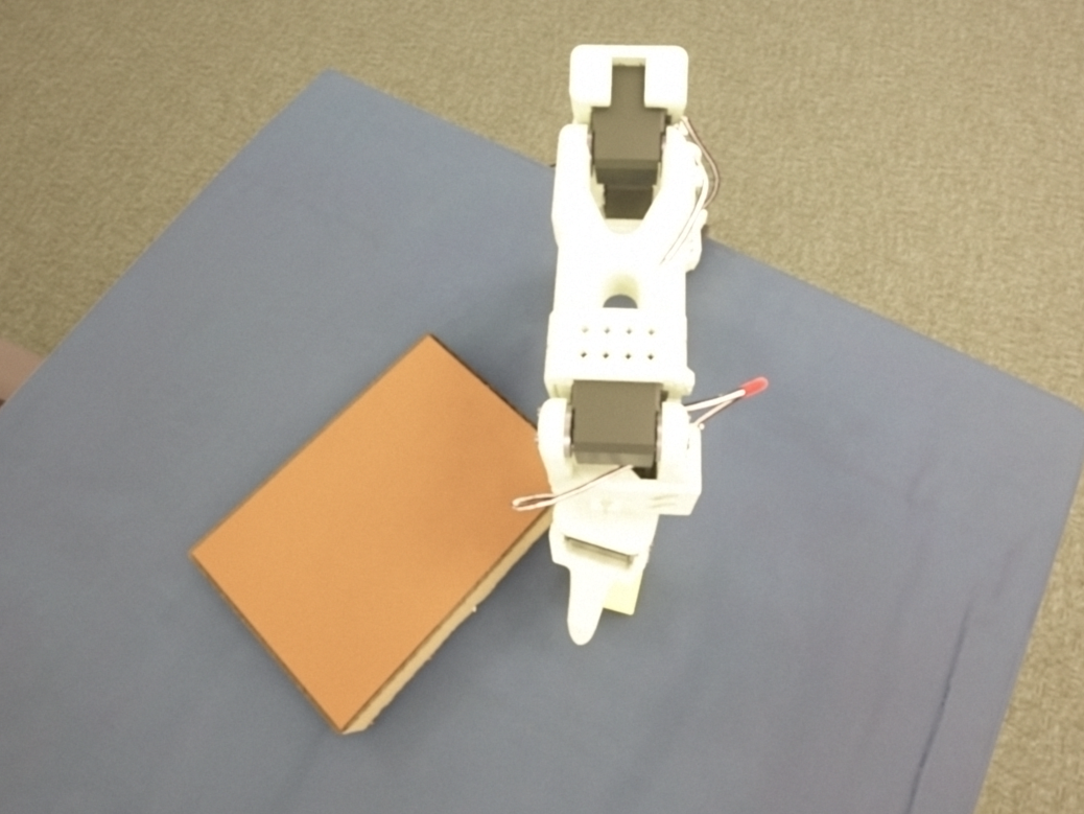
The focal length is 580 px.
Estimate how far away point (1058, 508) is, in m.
0.425
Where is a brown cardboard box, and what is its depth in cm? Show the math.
Pixel: (370, 574)
Endpoints: (309, 439), (468, 614)
Size in pixels = sqrt((468 - 309)**2 + (614 - 439)**2) = 236 px
Real size ~ 16.8 cm
Depth = focal length * real size / size in pixels = 580 * 16.8 / 236 = 41.3 cm
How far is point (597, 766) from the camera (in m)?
0.376
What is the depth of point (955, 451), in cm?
44.1
